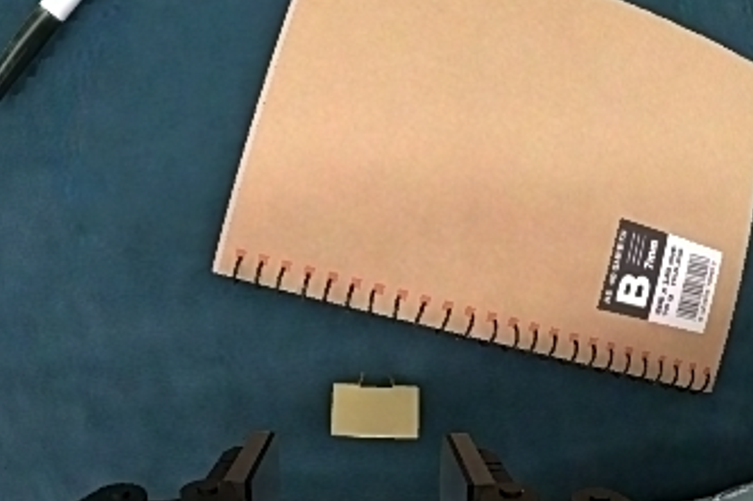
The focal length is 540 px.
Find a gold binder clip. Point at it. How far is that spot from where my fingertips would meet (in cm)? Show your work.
Where the fingertips would meet: pixel (359, 470), depth ≈ 14.6 cm
Gold binder clip: pixel (357, 413), depth ≈ 19.6 cm
Ahead = object depth - fingertip depth = 19.6 - 14.6 = 5.0 cm
Right of the fingertips ≈ -0.1 cm
Down from the fingertips ≈ -0.5 cm
Distance = sqrt(ahead^2 + right^2 + down^2) = sqrt(5.0^2 + (-0.1)^2 + (-0.5)^2) = 5.0 cm
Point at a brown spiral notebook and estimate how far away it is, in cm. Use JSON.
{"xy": [509, 123], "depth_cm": 18.7}
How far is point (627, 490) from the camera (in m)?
0.208
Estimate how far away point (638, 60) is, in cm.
18.4
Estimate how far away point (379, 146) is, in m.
0.187
